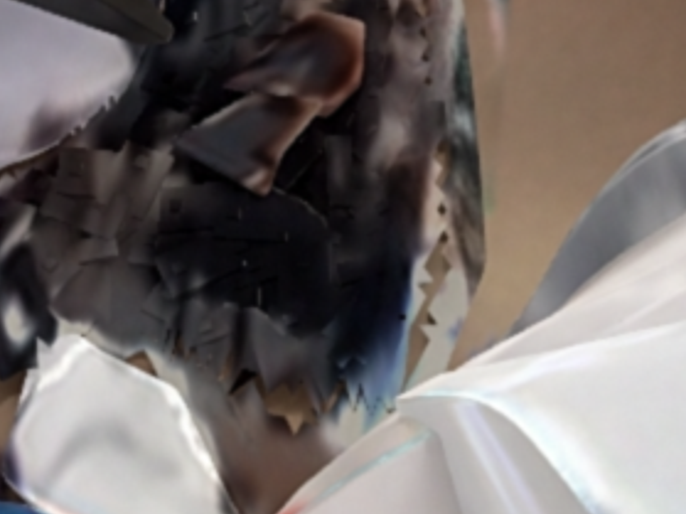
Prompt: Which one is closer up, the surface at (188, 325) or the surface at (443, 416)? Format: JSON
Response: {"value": "surface at (443, 416)"}

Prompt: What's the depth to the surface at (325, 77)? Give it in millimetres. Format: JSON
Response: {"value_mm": 938}

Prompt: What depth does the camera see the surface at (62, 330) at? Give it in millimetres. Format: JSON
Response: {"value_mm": 915}

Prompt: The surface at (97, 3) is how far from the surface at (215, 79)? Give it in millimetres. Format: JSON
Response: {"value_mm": 62}

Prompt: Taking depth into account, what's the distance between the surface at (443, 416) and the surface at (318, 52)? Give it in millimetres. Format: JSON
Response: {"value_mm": 325}

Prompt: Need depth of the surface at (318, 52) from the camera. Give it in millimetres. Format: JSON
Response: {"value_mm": 942}

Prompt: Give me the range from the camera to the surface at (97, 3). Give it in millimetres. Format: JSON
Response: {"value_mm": 890}

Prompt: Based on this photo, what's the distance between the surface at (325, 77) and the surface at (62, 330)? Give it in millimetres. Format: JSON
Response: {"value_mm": 91}

